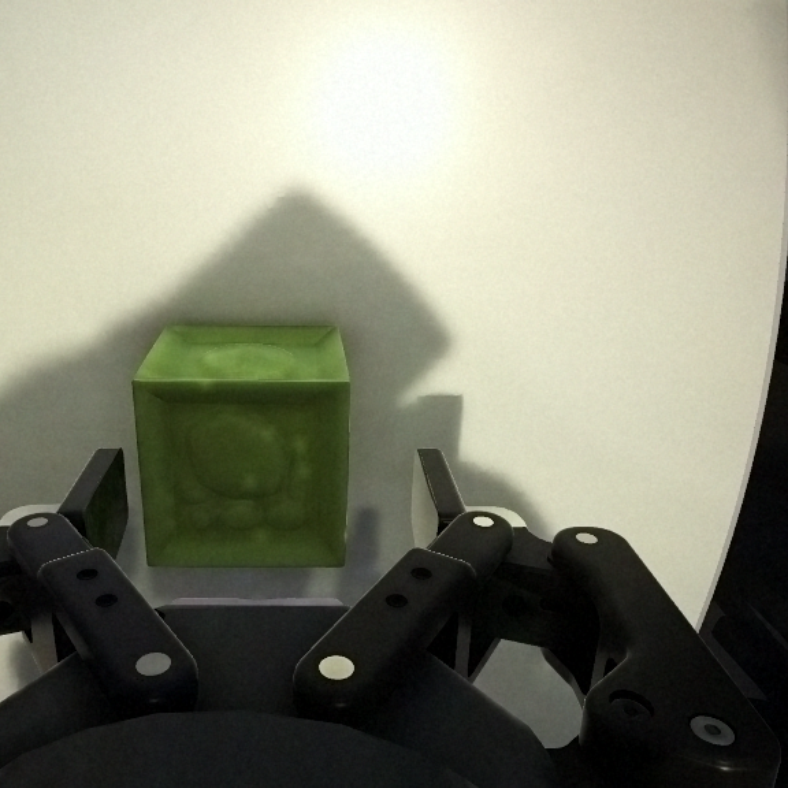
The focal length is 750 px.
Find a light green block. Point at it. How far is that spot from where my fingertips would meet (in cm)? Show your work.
Where the fingertips would meet: at (270, 468), depth ≈ 20.5 cm
Light green block: at (285, 409), depth ≈ 19.1 cm
Ahead = object depth - fingertip depth = 19.1 - 20.5 = -1.4 cm
Right of the fingertips ≈ 0.4 cm
Down from the fingertips ≈ -1.6 cm
Total distance = √(ahead² + right² + down²) = √((-1.4)² + 0.4² + (-1.6)²) = 2.2 cm
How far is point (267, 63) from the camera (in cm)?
20.9
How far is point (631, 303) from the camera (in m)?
0.23
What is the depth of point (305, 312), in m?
0.23
